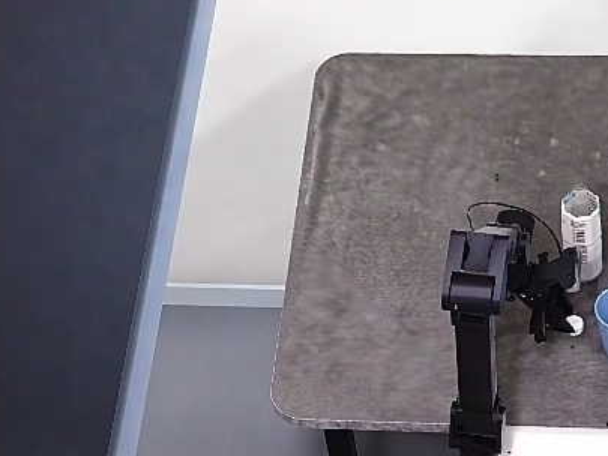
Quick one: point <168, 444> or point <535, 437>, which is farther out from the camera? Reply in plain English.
Comparing how far point <535, 437> and point <168, 444> are from the camera, the farther is point <168, 444>.
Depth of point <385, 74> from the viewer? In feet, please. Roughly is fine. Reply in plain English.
In this image, the depth of point <385, 74> is roughly 15 feet.
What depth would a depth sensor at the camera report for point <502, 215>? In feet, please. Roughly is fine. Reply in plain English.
Looking through the camera, point <502, 215> is about 13 feet away.
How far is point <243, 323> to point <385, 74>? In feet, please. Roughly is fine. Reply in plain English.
The actual distance between point <243, 323> and point <385, 74> is close to 3 feet.
